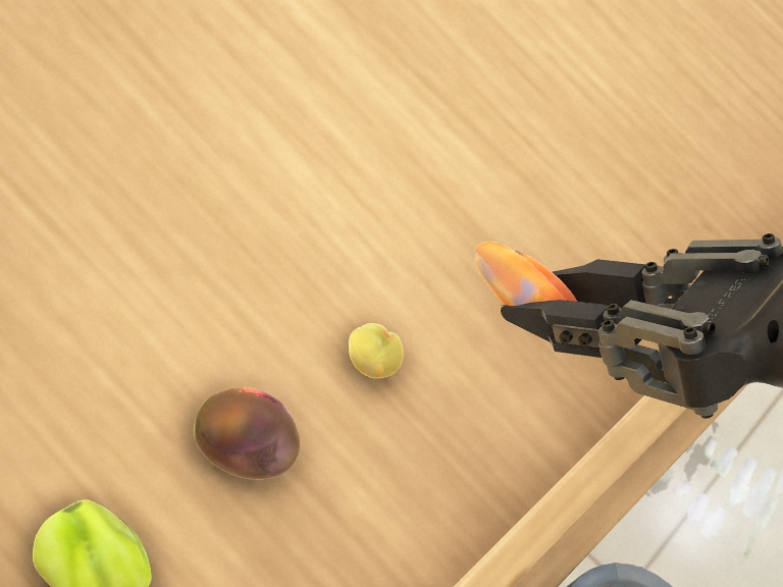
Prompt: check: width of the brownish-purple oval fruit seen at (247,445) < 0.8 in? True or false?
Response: false

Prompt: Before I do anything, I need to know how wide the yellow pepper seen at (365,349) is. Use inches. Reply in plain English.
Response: Just about 1.0 in.

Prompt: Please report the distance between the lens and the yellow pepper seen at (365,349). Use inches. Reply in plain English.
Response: I'd estimate 27.4 in.

